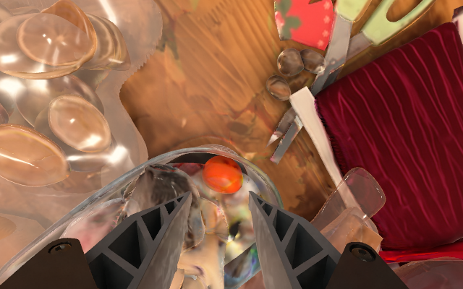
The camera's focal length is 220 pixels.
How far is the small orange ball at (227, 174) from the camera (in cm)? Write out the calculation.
Physical span ~ 2.9 cm
Edges: (202, 174), (242, 174)
Span in pixels = 242 - 202 = 40 px
Depth = focal length * physical span / span in pixels = 220 * 2.9 / 40 = 15.9 cm
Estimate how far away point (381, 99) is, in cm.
18.6
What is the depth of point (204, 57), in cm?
20.1
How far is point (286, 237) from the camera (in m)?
0.070
